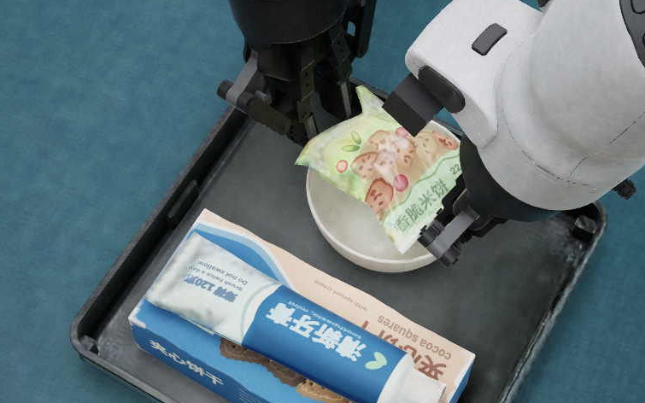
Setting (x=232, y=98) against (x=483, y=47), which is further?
(x=232, y=98)

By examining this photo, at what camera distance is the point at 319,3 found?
78.6 centimetres

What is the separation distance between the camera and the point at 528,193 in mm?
703

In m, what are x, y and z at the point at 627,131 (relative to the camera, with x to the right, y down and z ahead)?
(0.137, -0.032, 0.605)

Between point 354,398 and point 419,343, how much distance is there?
2.60 inches

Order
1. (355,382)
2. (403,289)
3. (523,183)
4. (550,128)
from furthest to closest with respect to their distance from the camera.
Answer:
(403,289) > (355,382) > (523,183) > (550,128)

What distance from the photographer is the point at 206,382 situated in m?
0.894

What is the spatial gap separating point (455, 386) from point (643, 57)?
345 millimetres

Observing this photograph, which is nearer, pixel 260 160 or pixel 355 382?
pixel 355 382

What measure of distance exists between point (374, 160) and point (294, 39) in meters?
0.120

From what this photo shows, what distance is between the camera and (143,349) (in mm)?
918

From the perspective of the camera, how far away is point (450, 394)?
2.804ft

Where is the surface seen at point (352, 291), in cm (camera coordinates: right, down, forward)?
(2.0, 5.9, 88.6)

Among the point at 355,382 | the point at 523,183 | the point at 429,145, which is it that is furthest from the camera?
the point at 429,145

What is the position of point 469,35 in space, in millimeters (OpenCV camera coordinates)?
(77, -87, 707)

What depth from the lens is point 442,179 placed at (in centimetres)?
88.8

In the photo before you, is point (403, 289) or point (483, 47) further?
point (403, 289)

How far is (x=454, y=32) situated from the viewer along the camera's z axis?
2.322ft

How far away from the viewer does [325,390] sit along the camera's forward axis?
2.802 ft

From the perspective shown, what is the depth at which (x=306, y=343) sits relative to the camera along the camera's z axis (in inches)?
33.05

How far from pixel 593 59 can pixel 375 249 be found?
387 millimetres

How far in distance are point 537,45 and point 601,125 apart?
0.169 ft
